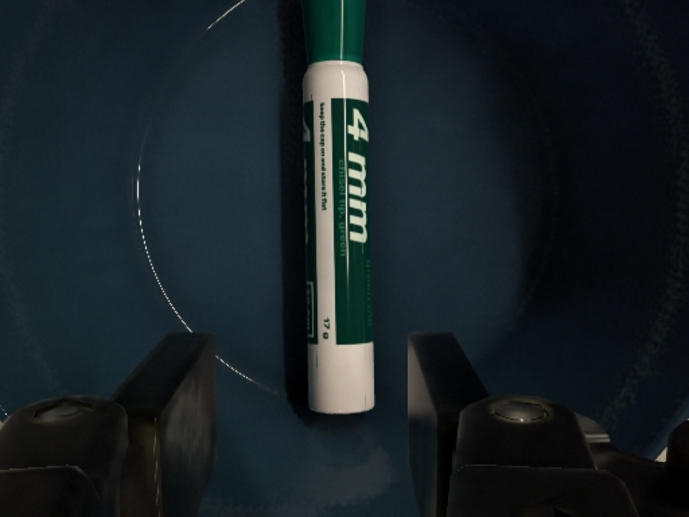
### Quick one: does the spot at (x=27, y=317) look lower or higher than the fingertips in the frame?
Higher

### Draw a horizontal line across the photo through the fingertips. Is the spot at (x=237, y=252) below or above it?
Above

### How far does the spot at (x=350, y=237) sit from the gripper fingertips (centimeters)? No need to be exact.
9 cm

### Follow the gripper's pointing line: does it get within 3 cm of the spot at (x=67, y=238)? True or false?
False

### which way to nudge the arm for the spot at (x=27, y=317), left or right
Left

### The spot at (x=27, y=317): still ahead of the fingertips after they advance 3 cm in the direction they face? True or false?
True

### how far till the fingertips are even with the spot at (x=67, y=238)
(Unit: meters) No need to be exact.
0.08 m

